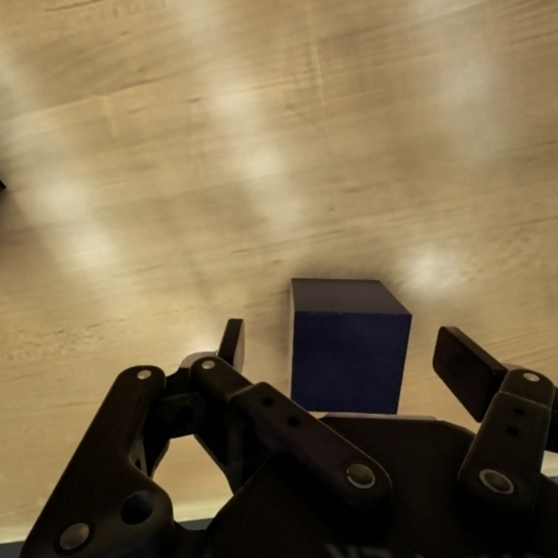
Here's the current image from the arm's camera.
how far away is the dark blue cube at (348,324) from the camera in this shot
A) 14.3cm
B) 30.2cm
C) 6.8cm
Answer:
A) 14.3cm
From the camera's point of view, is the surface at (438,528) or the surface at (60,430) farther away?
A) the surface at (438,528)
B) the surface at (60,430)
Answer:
B) the surface at (60,430)
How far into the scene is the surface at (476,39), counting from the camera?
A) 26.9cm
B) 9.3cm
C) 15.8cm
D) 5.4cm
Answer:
C) 15.8cm
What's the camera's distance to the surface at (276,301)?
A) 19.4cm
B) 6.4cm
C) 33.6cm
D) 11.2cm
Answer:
A) 19.4cm
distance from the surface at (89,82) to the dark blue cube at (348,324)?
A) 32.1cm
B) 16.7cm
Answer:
B) 16.7cm
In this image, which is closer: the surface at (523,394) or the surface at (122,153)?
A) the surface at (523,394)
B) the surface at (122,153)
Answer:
A) the surface at (523,394)
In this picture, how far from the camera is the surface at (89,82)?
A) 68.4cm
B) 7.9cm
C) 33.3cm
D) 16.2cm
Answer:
D) 16.2cm
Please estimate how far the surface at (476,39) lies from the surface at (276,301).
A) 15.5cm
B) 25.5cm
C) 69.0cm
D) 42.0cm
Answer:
A) 15.5cm
